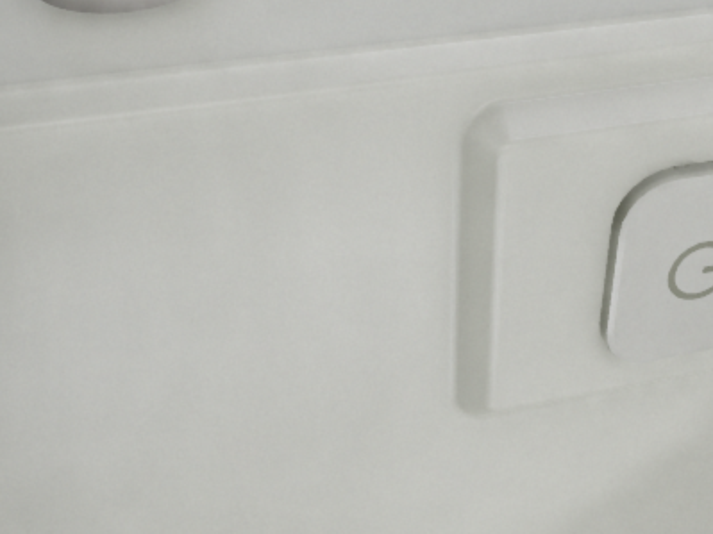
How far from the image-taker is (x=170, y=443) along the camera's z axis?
0.087 meters

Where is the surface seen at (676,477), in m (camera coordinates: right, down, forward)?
(0.030, 0.020, 0.104)

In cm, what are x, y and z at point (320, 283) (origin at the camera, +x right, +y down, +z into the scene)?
(-0.3, 0.1, 8.1)

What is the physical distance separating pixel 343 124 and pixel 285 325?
0.055 feet

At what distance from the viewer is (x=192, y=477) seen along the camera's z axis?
0.089 m

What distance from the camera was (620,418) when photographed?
0.097m

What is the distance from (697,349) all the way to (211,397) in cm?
3.9

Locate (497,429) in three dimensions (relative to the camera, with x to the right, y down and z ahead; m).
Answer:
(0.012, 0.014, 0.094)

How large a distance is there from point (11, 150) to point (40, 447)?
25 millimetres

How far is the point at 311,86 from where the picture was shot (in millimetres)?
72

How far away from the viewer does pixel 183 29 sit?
0.075 m

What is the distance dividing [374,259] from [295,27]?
17 mm

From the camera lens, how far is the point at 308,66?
0.235 ft

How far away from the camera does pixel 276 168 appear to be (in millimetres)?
75

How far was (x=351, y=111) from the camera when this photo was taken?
73mm

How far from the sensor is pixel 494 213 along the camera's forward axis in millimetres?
78
